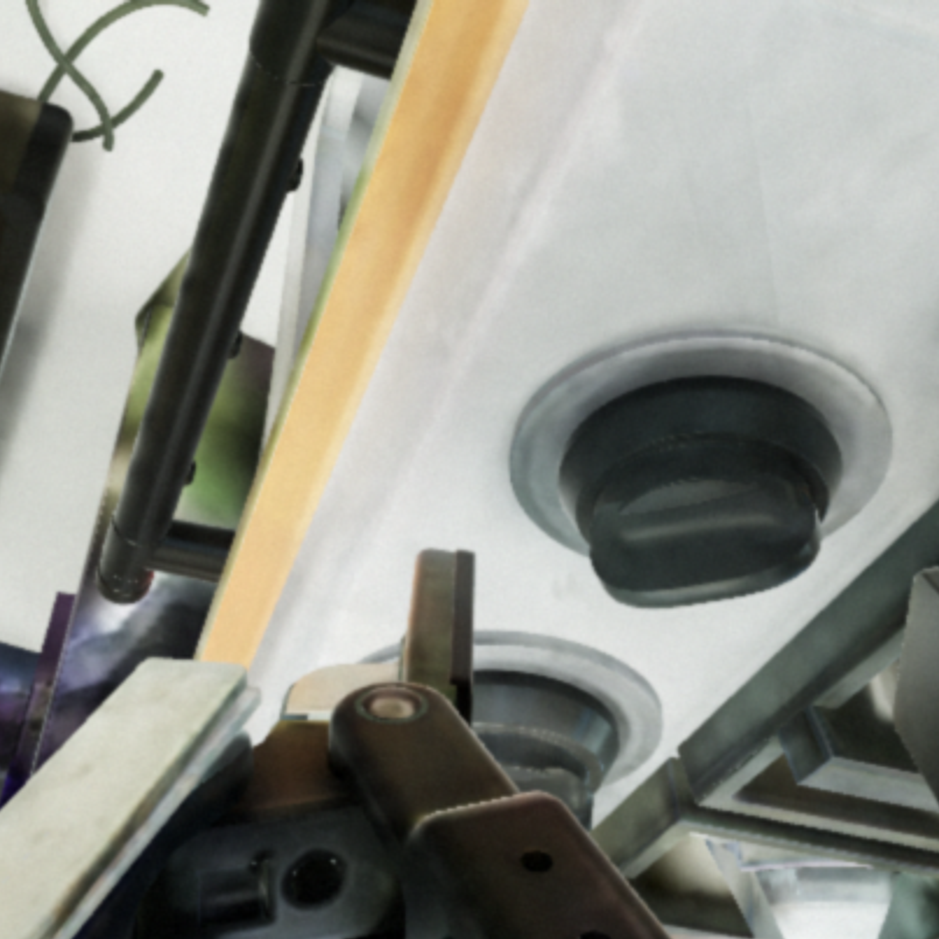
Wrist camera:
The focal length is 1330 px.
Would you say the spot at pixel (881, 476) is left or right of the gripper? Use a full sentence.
To reach the spot at pixel (881, 476), the hand has to go right.
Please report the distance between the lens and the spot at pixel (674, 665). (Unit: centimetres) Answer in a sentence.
The camera's distance to the spot at pixel (674, 665) comes out to 22.2cm.
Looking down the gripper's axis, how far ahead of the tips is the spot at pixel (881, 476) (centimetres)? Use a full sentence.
The spot at pixel (881, 476) lies ahead of the gripper tips, along the gripper axis, by 1.3cm.
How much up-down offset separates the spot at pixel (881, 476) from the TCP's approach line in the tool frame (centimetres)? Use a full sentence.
In the tool frame, the up-or-down offset from the tool line to the spot at pixel (881, 476) is 1.3cm up.
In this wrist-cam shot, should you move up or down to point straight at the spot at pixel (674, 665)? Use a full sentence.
For the fingers to point right at the spot at pixel (674, 665), the wrist-cam view says move down.
